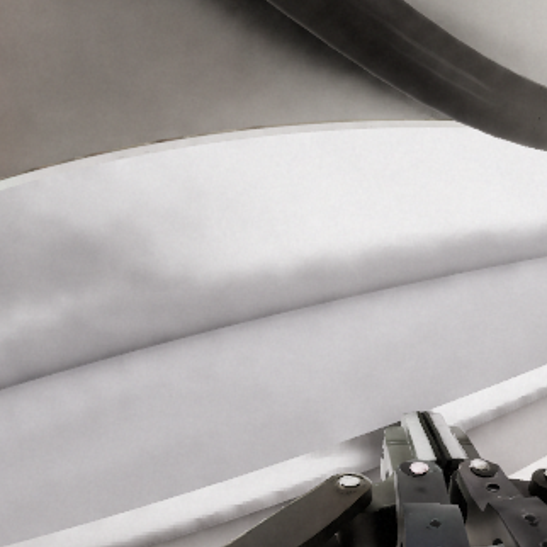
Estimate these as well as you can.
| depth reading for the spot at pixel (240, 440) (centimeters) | 15.7 |
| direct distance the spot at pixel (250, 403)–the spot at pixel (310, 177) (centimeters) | 13.8 |
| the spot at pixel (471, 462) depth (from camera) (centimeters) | 10.9 |
